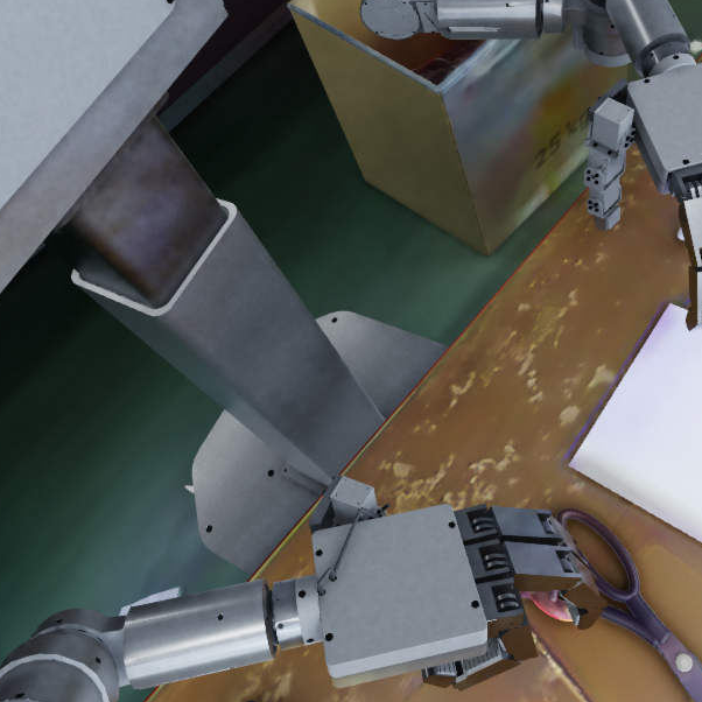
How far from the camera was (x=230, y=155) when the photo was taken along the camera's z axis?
2331mm

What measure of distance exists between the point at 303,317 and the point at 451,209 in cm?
100.7

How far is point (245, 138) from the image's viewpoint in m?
2.35

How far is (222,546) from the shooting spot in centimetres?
122.2

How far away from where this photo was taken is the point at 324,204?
2.09 meters

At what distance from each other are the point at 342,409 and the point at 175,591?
2.938ft

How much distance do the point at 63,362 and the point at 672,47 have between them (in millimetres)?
1945

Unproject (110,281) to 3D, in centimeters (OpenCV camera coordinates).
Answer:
(-22.7, -6.7, 65.8)

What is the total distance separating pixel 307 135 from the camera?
226.3cm

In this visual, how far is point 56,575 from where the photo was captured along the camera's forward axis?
1.78 m

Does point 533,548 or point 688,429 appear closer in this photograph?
point 533,548

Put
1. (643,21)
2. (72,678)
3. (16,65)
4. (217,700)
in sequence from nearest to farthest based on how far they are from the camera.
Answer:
(72,678), (16,65), (643,21), (217,700)

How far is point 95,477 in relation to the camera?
6.182ft

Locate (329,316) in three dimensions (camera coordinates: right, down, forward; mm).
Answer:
(-42, -72, 1379)

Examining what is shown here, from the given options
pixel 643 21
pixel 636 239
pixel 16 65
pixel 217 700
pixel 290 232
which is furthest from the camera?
pixel 290 232

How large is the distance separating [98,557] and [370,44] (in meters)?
1.50

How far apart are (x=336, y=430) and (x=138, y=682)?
59.6 centimetres

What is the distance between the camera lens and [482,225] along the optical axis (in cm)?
170.5

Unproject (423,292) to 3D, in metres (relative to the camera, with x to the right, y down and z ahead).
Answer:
(0.200, -0.163, 1.835)

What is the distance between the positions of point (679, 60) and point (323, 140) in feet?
5.78

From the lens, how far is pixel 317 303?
6.320 feet

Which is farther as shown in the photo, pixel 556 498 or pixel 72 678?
pixel 556 498

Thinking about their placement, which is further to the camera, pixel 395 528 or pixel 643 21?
pixel 643 21
